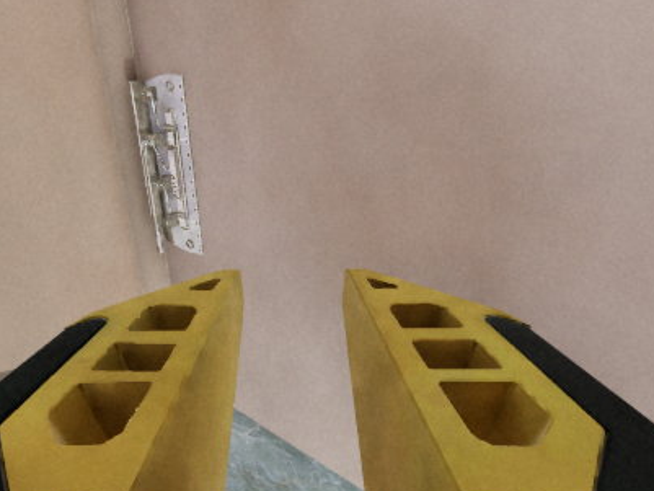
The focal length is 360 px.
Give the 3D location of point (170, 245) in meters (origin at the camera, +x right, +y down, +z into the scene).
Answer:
(-0.101, -0.001, 0.217)

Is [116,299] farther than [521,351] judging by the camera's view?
Yes

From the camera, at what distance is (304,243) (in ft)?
0.542

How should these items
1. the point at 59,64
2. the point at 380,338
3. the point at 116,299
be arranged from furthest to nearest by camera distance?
the point at 116,299 → the point at 59,64 → the point at 380,338

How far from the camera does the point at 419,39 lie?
114mm

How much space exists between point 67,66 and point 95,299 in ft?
0.355

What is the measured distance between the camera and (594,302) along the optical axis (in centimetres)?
11.9

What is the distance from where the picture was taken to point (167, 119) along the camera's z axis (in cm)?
17.3

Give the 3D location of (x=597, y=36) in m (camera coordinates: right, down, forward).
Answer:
(0.066, -0.054, 0.097)

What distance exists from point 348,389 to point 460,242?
0.303 ft

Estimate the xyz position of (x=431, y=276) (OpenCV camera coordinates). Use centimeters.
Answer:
(3.5, 1.0, 14.1)

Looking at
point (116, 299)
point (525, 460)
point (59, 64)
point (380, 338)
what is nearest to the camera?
point (525, 460)

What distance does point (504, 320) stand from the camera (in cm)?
6.8

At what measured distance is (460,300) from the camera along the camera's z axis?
0.075 meters

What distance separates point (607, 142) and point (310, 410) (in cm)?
17.1

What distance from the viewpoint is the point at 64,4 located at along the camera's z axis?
0.135m

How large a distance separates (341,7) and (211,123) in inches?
3.17

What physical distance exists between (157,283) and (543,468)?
22.7 centimetres

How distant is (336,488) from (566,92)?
215 mm

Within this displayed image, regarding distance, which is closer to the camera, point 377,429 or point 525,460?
point 525,460

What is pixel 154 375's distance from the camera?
0.050 m

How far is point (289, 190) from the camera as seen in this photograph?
15.9 centimetres
